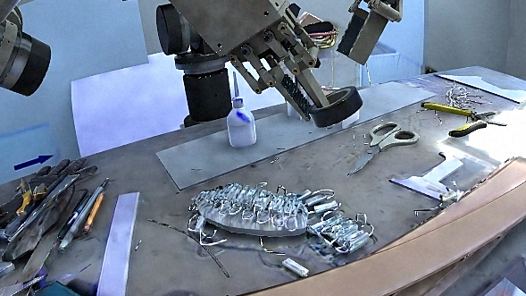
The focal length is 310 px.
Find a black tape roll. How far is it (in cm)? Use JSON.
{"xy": [347, 97], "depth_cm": 30.0}
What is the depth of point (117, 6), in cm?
114.8
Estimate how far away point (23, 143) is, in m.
1.142
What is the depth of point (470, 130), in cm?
45.8
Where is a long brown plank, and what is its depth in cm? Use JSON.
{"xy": [433, 249], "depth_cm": 22.0}
